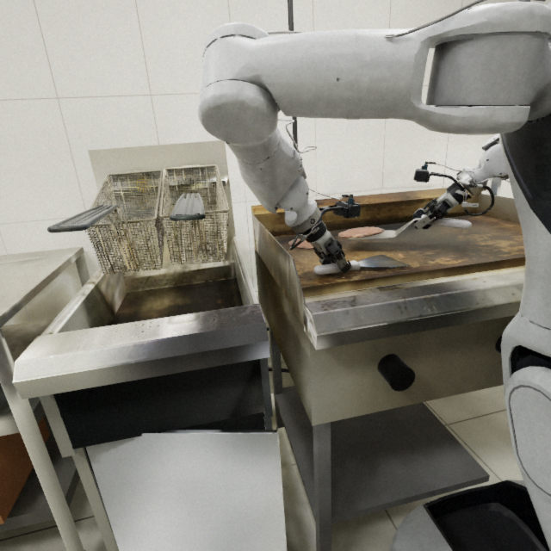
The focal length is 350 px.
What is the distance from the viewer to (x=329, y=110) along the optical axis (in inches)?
16.21

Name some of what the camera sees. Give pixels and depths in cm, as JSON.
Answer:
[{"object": "white handled metal spatula", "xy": [371, 261], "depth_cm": 91.8}, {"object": "larger pink raw burger patty", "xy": [355, 232], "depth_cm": 106.1}, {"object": "wire fryer basket", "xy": [82, 219], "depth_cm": 55.8}]

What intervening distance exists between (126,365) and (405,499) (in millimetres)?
945

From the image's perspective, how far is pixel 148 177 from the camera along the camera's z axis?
1.064 metres

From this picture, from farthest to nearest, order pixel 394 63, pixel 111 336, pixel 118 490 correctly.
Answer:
pixel 118 490
pixel 111 336
pixel 394 63

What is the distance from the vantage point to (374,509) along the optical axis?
1023mm

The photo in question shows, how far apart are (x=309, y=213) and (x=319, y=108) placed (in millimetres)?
343

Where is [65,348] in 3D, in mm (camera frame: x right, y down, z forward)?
(-352, 122, 583)

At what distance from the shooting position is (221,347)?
0.592 metres

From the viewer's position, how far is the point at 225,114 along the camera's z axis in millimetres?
414

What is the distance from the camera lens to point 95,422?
2.123 ft

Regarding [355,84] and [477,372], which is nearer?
[355,84]

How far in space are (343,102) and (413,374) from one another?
54.2cm

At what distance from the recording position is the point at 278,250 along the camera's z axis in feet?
2.815

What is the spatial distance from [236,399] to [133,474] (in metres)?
0.270

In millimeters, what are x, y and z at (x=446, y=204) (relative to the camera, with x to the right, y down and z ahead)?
(454, -189, 927)

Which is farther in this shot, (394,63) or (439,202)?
(439,202)

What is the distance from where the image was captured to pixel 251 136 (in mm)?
455
